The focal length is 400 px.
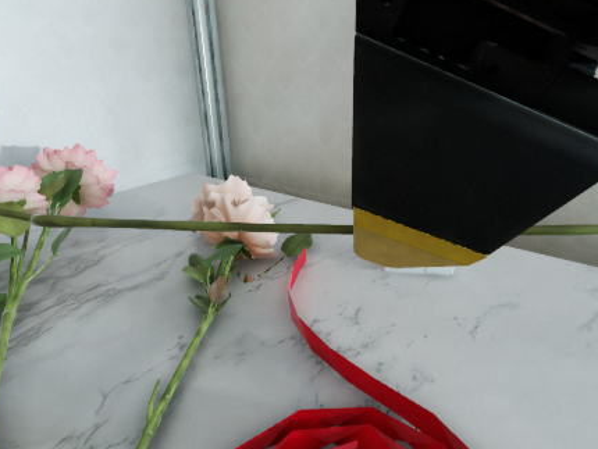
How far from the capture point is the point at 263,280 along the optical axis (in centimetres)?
34.6

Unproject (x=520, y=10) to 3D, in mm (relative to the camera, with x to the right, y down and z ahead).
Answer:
(42, -40, 68)

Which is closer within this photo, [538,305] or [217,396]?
[217,396]

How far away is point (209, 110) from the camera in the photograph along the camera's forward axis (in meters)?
0.639

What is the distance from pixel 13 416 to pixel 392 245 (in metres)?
0.239

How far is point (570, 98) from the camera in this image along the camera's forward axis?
0.247 feet

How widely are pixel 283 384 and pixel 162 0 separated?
1.838 feet

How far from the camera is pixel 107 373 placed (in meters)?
0.258

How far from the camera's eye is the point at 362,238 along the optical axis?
0.339 feet

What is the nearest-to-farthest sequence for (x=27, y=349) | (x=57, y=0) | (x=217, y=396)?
(x=217, y=396) < (x=27, y=349) < (x=57, y=0)

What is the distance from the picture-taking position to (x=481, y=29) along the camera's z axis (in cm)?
7.8

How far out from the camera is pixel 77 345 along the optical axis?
0.932 feet

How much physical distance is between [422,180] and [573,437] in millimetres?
191

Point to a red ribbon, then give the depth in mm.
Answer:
(363, 434), 192 mm

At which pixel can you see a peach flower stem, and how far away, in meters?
(234, 241), 0.361 meters

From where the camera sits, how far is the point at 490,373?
23.1 cm

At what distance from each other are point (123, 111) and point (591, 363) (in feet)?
1.941

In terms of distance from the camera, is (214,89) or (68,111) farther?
(214,89)

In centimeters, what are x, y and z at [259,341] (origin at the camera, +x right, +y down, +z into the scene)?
(-2.5, 7.7, 27.4)
